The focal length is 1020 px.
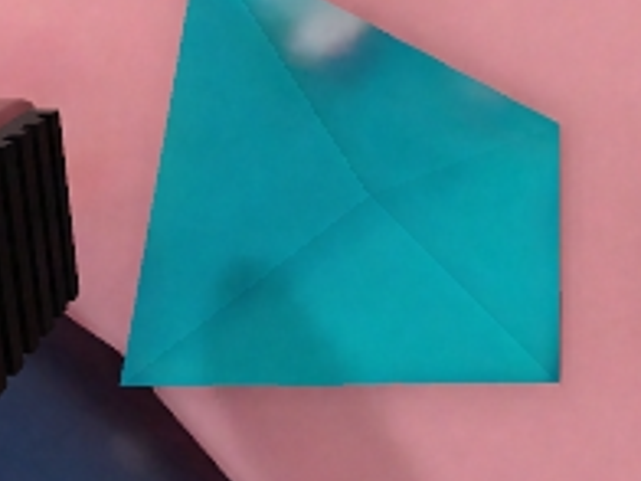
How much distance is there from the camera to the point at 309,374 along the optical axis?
138mm

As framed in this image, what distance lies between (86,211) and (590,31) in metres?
0.075

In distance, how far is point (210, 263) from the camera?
13.9cm

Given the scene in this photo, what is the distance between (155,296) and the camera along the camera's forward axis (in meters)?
0.140

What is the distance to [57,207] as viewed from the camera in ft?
0.347

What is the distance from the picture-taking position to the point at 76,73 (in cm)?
14.7

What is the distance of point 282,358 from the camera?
0.138 meters

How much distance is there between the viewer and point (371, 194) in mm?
134

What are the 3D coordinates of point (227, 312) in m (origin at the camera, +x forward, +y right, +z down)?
(0.138, -0.012, 0.010)

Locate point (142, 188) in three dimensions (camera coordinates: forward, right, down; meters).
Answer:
(0.144, -0.025, -0.007)

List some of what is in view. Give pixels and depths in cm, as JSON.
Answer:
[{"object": "teal paper", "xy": [423, 263], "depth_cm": 13.5}]

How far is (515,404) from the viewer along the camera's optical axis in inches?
5.41

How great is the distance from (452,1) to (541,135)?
0.023m
